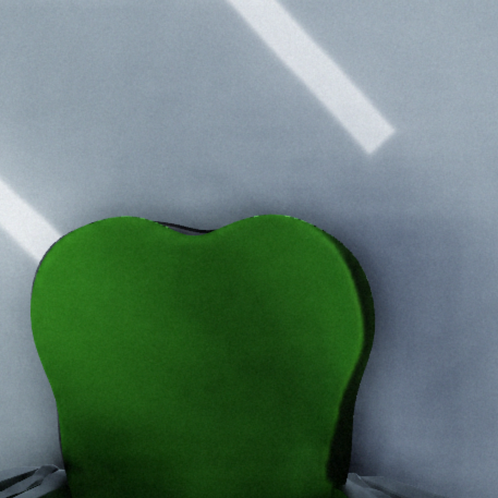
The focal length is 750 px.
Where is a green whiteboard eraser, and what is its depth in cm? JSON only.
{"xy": [194, 391], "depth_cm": 8.7}
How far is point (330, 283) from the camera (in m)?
0.084
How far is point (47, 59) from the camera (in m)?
0.097
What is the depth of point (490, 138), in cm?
9.8
